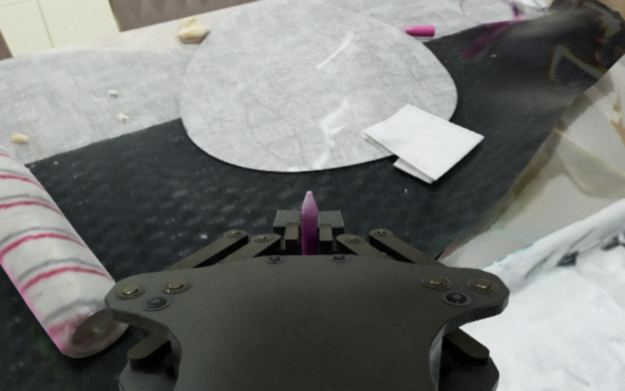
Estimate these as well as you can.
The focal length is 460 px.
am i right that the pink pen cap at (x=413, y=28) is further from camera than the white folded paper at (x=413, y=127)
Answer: Yes.
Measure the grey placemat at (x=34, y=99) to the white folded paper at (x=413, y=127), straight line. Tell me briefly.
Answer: About 44.7 cm, straight-line.
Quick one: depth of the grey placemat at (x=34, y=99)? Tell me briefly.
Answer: About 55.4 cm.
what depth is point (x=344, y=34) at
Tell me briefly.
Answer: Depth: 64.9 cm.
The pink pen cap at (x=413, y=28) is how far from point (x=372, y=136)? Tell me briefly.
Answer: My estimate is 24.7 cm.
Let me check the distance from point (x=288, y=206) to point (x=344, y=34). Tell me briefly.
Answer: Straight line: 32.4 cm.
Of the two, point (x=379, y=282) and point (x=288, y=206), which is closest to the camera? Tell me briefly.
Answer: Point (x=379, y=282) is closer.
